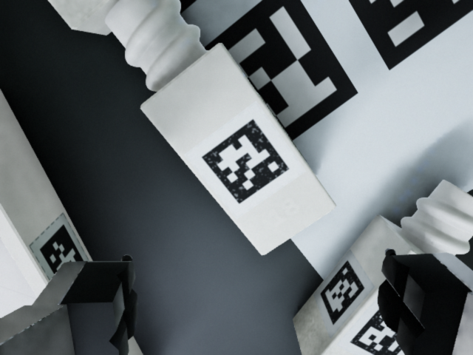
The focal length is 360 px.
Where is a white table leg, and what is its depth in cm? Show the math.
Position in the image: (224, 121)
Edge pixels: (170, 145), (252, 85)
Span in pixels = √((252 − 170)² + (145 − 85)²) = 102 px
Actual span ≈ 3.0 cm
Depth = focal length × actual span / span in pixels = 360 × 3.0 / 102 = 10.6 cm
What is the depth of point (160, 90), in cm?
10.3
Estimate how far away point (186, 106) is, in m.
0.105
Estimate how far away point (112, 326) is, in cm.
6.8
